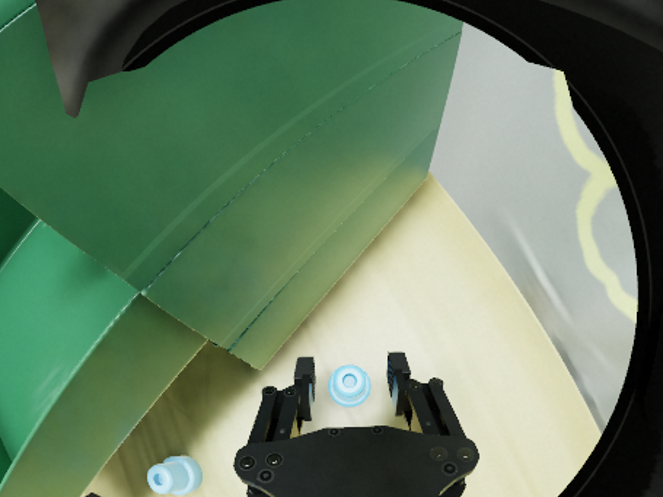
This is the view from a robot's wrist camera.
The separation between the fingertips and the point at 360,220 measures 8.6 centimeters.
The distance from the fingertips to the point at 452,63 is 18.6 centimeters.
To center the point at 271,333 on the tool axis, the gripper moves 4.5 centimeters to the left and 0.7 centimeters up.
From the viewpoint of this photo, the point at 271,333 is 19.0 centimeters away.
